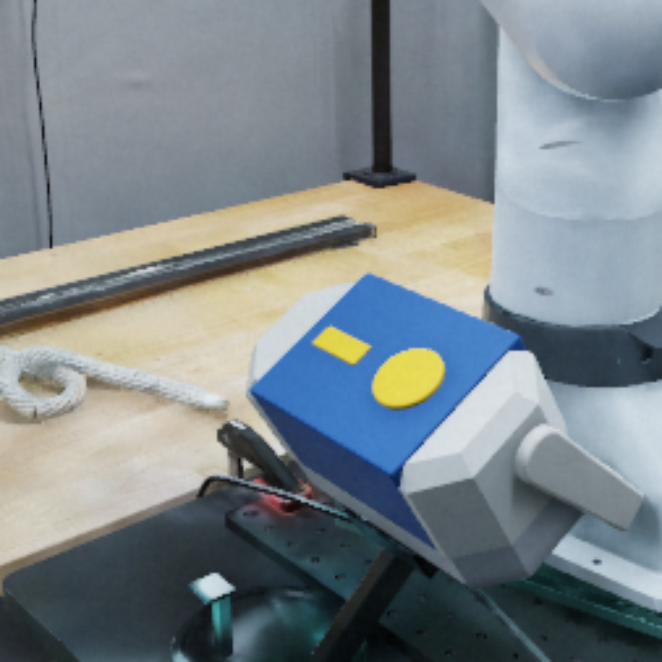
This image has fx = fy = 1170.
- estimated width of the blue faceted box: 0.190 metres
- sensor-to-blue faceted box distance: 0.570 metres
